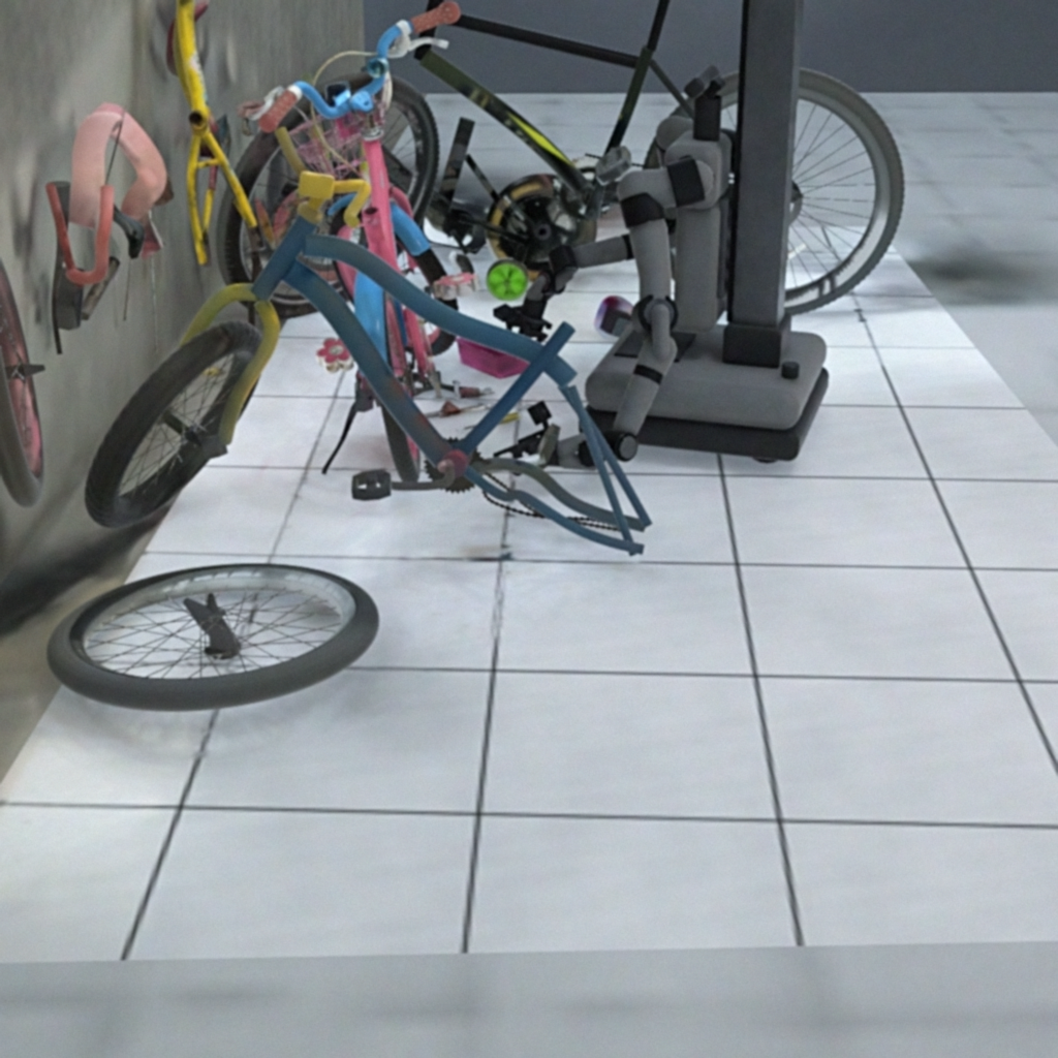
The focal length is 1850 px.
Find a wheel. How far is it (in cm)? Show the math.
Pixel: (151, 592)
Endpoints: (46, 658), (378, 616)
Size in the image = √((378 - 46)² + (658 - 616)²) = 335 px
Real size ≈ 55.7 cm
Depth = focal length × real size / size in the image = 1850 × 55.7 / 335 = 307.6 cm
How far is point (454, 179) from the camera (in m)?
5.122
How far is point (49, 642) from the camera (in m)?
3.147
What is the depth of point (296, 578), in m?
3.373
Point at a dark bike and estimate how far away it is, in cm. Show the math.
Pixel: (522, 126)
Endpoints: (425, 53), (585, 184)
Size in the image = √((585 - 425)² + (184 - 53)²) = 207 px
Real size ≈ 53.3 cm
Depth = focal length × real size / size in the image = 1850 × 53.3 / 207 = 476.4 cm
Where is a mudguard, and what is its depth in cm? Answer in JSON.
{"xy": [131, 142], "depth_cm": 388.4}
